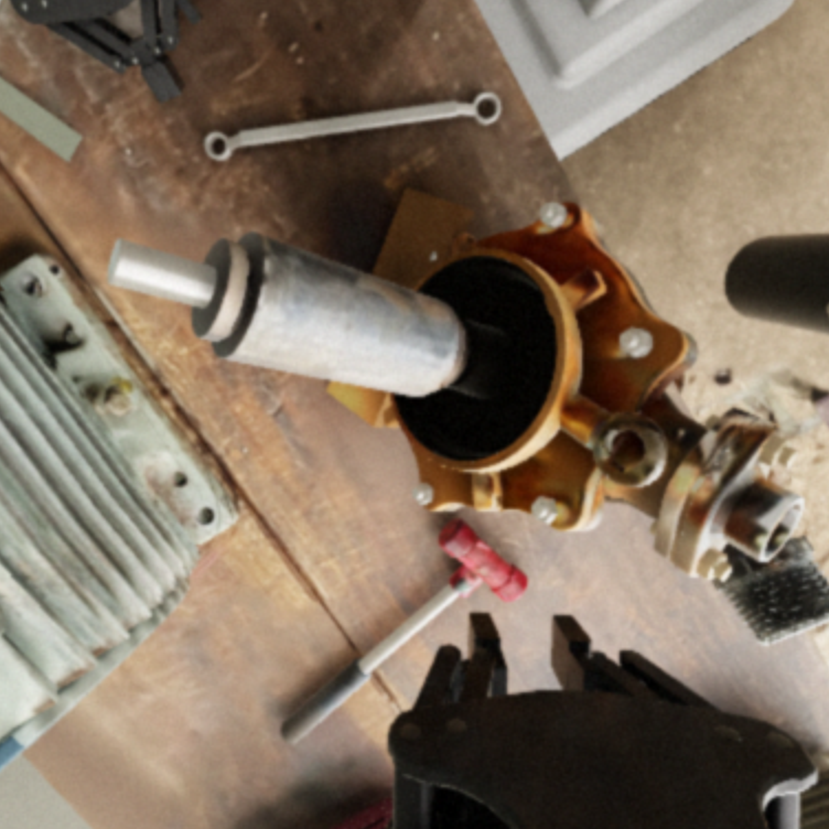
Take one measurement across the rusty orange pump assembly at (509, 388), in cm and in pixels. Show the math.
Physical size ≈ 19.6 cm
Opposite edges: (425, 508), (608, 250)
Size in the image = √((608 - 425)² + (508 - 250)²) = 316 px
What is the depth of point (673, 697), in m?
0.135
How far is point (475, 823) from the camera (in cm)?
11.3
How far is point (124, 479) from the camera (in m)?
0.378
